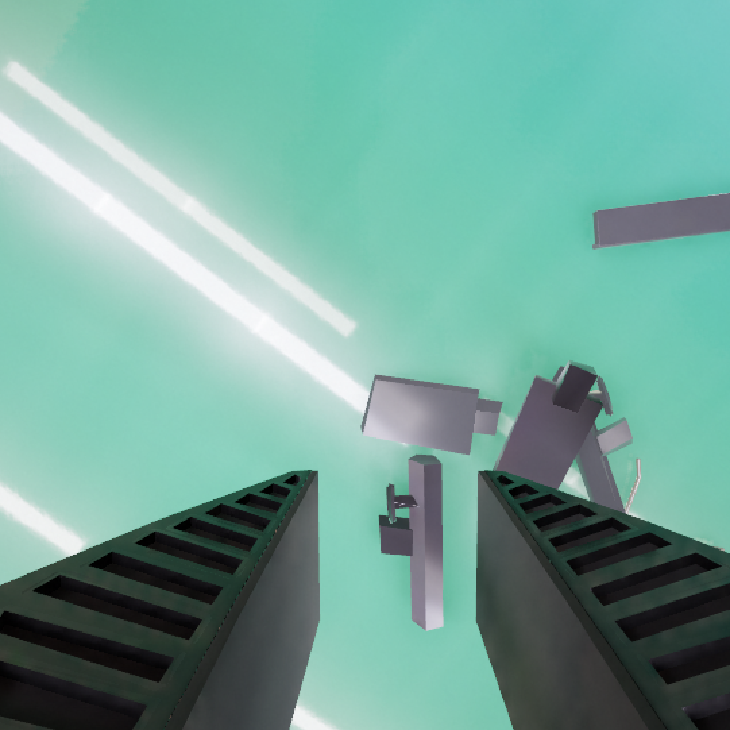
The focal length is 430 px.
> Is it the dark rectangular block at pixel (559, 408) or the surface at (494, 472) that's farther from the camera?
The dark rectangular block at pixel (559, 408)
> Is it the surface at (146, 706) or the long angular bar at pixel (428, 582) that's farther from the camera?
The long angular bar at pixel (428, 582)
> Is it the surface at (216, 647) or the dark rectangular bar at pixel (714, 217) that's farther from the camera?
The dark rectangular bar at pixel (714, 217)
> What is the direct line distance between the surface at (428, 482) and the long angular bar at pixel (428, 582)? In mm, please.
Roughly 27 mm
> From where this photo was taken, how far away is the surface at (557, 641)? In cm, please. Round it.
Roughly 4 cm
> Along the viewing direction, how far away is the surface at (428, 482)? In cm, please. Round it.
Roughly 11 cm
